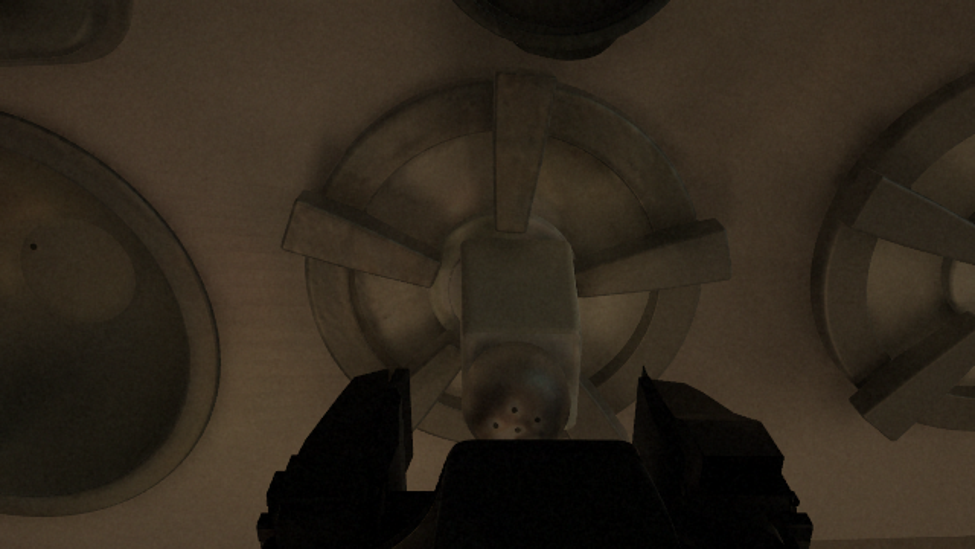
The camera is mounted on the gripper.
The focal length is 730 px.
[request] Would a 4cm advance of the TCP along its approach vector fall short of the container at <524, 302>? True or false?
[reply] False.
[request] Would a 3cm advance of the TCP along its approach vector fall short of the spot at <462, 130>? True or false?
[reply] True.
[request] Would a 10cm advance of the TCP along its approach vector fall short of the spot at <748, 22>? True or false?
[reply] False.
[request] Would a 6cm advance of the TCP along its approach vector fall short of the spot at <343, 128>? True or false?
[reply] True.
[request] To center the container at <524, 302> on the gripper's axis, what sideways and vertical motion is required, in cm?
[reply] Right 0.2cm, then up 1.6cm.
